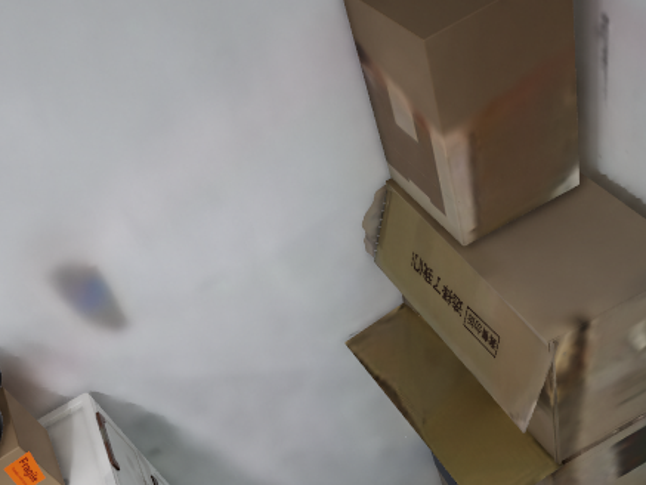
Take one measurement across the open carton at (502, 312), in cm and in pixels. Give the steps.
Actual span ≈ 60.7 cm
Edges: (392, 402), (631, 209)
Span in the image = √((631 - 392)² + (402 - 209)²) = 307 px
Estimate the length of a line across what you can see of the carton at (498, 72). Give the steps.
Actual span ≈ 35.3 cm
Edges: (371, 106), (574, 52)
Span in the image = √((574 - 371)² + (106 - 52)²) = 210 px
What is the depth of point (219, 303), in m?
1.571
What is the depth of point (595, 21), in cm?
115.0
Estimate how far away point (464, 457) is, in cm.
144.9
